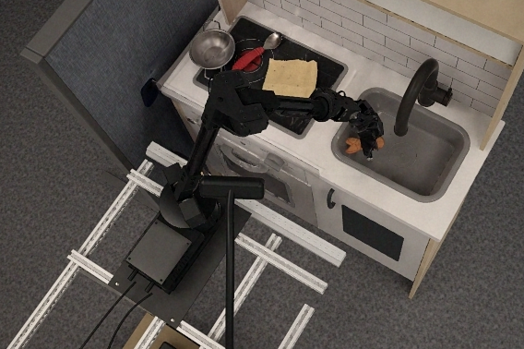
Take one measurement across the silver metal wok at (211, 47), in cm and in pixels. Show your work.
Real size ≈ 10.1 cm
Endpoints: (194, 64), (228, 32)
Size in the image = √((228 - 194)² + (64 - 32)²) = 47 px
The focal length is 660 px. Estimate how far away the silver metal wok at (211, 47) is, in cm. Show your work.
Depth = focal length × real size / size in the image = 660 × 10.1 / 47 = 141.8 cm
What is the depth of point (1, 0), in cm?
234.8
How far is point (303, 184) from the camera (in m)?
1.442
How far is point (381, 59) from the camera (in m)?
1.371
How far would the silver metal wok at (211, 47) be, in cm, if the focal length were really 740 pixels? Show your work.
Depth = focal length × real size / size in the image = 740 × 10.1 / 47 = 159.0 cm
